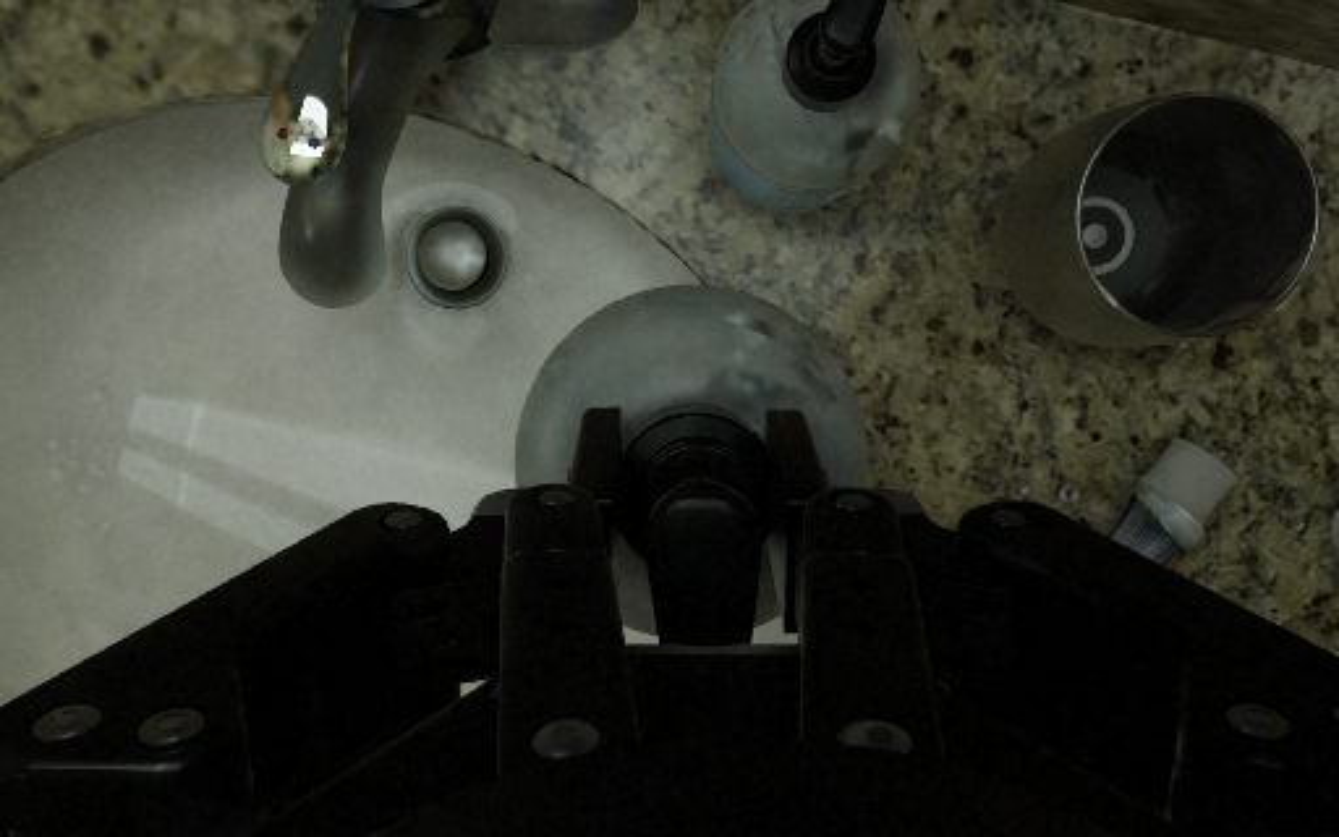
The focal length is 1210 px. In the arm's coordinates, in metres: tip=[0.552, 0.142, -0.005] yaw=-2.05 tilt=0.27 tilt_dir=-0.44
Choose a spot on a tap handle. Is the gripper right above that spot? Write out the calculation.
Tap handle: pixel (288, 134)
Where the gripper would land: (694, 463)
Error right in the image ≈ -0.125 m
Error up in the image ≈ 0.083 m
Image right, in the arm's axes = (cos(yaw), sin(yaw)) = (cos(-2.05), sin(-2.05)) = (-0.461, -0.887)
Image up, in the arm's axes = (-sin(yaw), cos(yaw)) = (0.887, -0.461)
Move = error right · image right + error up · image up = -0.125 · (-0.461, -0.887) + 0.083 · (0.887, -0.461) = (0.131, 0.073) m
New position = tip + move = (0.552, 0.142) + (0.131, 0.073) = (0.683, 0.215) m
Distance to move = √(0.131² + 0.073²) = 0.150 m
Lined up (within 0.02 m)? 0.150 ≥ 0.02, so no
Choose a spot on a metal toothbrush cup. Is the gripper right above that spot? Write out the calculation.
Metal toothbrush cup: pixel (1162, 226)
Where the gripper would land: (694, 463)
Error right in the image ≈ 0.189 m
Error up in the image ≈ 0.061 m
Image right, in the arm's axes = (cos(yaw), sin(yaw)) = (cos(-2.05), sin(-2.05)) = (-0.461, -0.887)
Image up, in the arm's axes = (-sin(yaw), cos(yaw)) = (0.887, -0.461)
Move = error right · image right + error up · image up = 0.189 · (-0.461, -0.887) + 0.061 · (0.887, -0.461) = (-0.033, -0.196) m
New position = tip + move = (0.552, 0.142) + (-0.033, -0.196) = (0.519, -0.054) m
Distance to move = √((-0.033)² + (-0.196)²) = 0.199 m
Lined up (within 0.02 m)? 0.199 ≥ 0.02, so no
